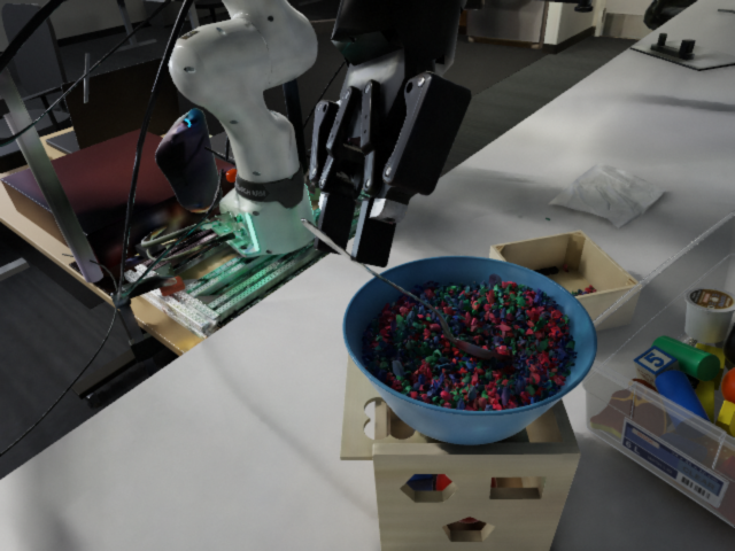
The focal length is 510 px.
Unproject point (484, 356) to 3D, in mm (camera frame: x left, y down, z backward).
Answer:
(-85, 59, -373)

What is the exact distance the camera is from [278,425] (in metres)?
0.545

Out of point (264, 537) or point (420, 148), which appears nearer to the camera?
point (420, 148)

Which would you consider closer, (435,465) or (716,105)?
(435,465)

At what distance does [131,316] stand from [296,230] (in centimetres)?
32.2

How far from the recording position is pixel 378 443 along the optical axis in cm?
35.4

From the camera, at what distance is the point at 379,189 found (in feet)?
0.924

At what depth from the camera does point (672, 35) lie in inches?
68.48

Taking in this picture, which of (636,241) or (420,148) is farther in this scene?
(636,241)

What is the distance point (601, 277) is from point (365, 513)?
42.7cm

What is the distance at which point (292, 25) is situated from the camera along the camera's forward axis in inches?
30.82

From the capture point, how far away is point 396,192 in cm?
27.7

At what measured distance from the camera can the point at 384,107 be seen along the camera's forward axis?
0.288 meters

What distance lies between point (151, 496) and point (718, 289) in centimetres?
62.9

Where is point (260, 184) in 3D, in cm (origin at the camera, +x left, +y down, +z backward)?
(18.4, -15.6, -87.2)

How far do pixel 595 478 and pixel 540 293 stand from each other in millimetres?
203

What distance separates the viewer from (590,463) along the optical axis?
0.487 metres

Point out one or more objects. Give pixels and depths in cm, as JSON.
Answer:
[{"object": "white packet", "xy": [597, 194], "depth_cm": 88.4}, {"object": "metal spoon", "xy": [484, 352], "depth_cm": 36.6}, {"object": "coffee pod", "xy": [711, 304], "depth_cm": 53.8}, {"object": "blue bowl", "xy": [477, 424], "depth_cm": 30.4}]
